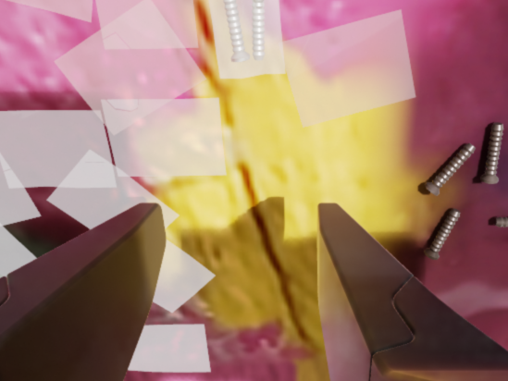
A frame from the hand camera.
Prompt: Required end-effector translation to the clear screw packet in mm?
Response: 1 millimetre to the left, 42 millimetres up, 19 millimetres forward.

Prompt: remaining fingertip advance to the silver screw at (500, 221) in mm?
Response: ~23 millimetres.

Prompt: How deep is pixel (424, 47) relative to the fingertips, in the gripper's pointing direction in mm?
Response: ~24 millimetres.

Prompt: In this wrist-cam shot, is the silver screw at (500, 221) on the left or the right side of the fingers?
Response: Right.

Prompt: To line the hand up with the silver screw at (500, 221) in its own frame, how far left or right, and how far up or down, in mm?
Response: Aligning the claw with the silver screw at (500, 221) in gripper coordinates takes 66 millimetres right and 13 millimetres down.

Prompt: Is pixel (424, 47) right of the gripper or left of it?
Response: Right.

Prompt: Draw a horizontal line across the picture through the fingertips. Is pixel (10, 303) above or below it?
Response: Pixel (10, 303) appears below the fingertips in the picture.

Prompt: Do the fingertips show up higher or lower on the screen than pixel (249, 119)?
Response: In the photo, the fingertips appear lower than pixel (249, 119).

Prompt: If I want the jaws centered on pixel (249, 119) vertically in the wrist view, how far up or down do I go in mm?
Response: 15 millimetres up.

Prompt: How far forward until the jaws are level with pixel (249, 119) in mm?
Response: ~25 millimetres.

